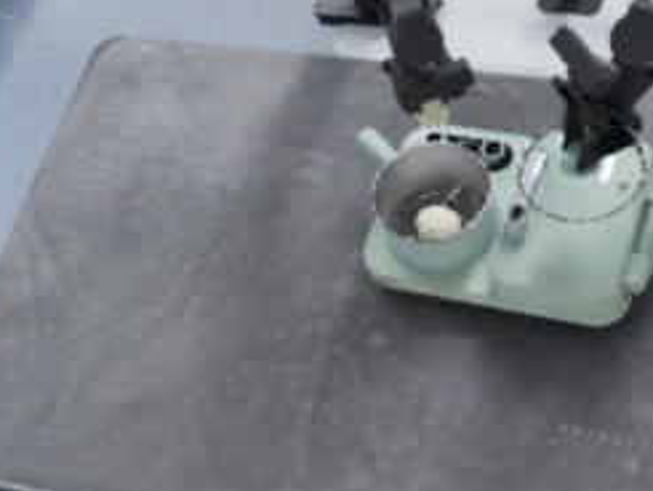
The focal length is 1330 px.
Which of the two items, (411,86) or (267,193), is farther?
(267,193)

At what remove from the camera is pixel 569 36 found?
1472 millimetres

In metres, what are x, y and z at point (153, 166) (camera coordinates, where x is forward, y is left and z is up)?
(2.042, 0.267, 0.121)

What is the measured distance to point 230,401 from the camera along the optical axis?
1.79 m

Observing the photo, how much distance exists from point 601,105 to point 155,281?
733 mm

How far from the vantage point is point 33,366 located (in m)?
1.89

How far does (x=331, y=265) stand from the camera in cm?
187.2

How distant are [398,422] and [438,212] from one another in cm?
27.7

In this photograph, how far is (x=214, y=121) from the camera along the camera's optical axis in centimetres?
206.4

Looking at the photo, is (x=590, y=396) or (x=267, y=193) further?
(x=267, y=193)

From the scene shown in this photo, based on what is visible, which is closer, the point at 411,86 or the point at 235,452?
the point at 411,86

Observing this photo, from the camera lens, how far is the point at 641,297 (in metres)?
1.74

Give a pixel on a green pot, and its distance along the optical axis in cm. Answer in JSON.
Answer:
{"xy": [395, 182], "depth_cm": 179.7}

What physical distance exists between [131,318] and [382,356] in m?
0.38

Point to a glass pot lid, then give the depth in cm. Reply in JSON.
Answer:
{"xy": [539, 185], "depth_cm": 162.4}

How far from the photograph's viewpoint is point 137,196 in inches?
79.46

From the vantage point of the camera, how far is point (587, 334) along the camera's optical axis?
5.664ft

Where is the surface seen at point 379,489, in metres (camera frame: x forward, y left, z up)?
(1.676, -0.067, -0.305)

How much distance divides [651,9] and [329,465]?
69.9 cm
